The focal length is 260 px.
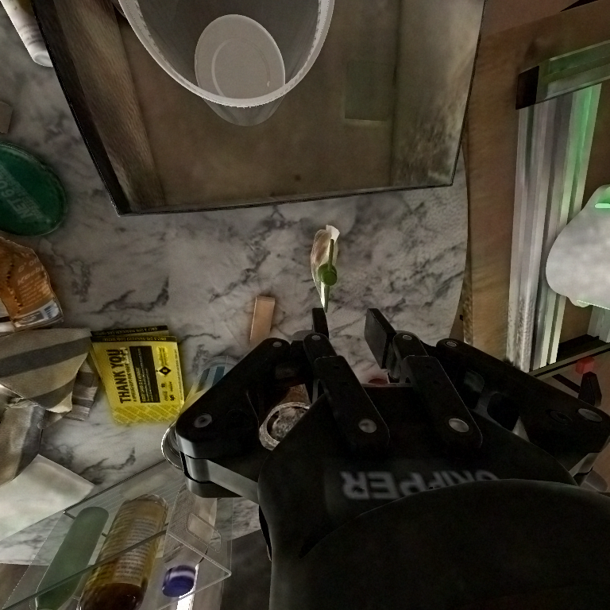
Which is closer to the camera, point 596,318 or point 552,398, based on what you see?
point 552,398

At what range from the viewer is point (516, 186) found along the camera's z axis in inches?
14.91

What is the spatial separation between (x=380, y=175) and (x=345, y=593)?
354 millimetres

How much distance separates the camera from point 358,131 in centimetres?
29.5

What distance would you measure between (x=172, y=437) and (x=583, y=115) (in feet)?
2.067

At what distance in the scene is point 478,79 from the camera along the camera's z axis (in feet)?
1.055

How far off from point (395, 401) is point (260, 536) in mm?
1356

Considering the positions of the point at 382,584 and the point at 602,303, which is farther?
the point at 602,303

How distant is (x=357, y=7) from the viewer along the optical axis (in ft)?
0.830

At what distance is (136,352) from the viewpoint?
0.353 metres

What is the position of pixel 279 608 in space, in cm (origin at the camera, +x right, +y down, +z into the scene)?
(-0.4, 4.8, 4.2)

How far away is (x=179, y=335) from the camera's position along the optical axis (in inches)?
14.07

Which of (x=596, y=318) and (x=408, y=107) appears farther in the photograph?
(x=596, y=318)

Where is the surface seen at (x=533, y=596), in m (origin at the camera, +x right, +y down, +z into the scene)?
(0.023, 0.029, 0.026)

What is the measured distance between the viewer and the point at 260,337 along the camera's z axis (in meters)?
0.362

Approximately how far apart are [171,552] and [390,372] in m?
0.456

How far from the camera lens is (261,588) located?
1.095 meters
